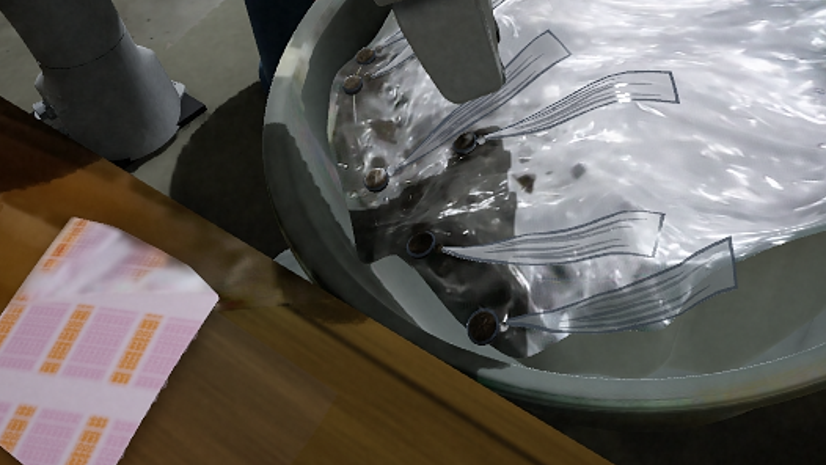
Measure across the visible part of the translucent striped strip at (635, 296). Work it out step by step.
Actual size ≈ 17.8 cm
Edge pixels: (474, 343), (736, 267)
Size in pixels = sqrt((736 - 474)^2 + (343 - 267)^2) = 273 px
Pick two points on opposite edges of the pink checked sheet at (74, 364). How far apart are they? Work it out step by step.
Actual size ≈ 13.4 cm
Edge pixels: (16, 458), (149, 245)
Size in pixels = sqrt((149 - 16)^2 + (458 - 245)^2) = 251 px
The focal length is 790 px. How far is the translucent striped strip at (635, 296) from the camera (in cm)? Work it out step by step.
Depth = focal length * actual size / size in pixels = 790 * 17.8 / 273 = 51.5 cm
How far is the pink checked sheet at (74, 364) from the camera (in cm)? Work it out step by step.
Depth = focal length * actual size / size in pixels = 790 * 13.4 / 251 = 42.2 cm
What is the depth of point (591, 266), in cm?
54.4
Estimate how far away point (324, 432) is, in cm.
38.5
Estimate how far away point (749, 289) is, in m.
0.522
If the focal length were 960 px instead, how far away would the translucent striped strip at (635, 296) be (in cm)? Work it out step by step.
Depth = focal length * actual size / size in pixels = 960 * 17.8 / 273 = 62.6 cm
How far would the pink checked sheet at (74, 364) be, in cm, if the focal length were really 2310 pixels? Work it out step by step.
Depth = focal length * actual size / size in pixels = 2310 * 13.4 / 251 = 123.3 cm
